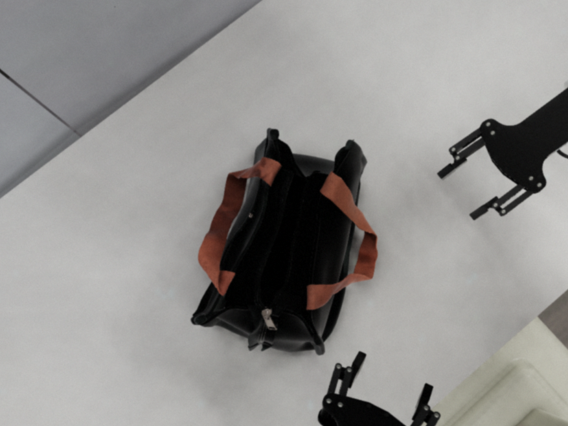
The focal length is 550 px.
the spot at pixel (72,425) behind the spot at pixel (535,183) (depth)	163 mm
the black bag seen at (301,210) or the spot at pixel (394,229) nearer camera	the black bag seen at (301,210)
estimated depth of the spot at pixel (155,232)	760 mm
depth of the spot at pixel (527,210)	760 mm
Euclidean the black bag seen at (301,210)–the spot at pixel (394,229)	226 mm
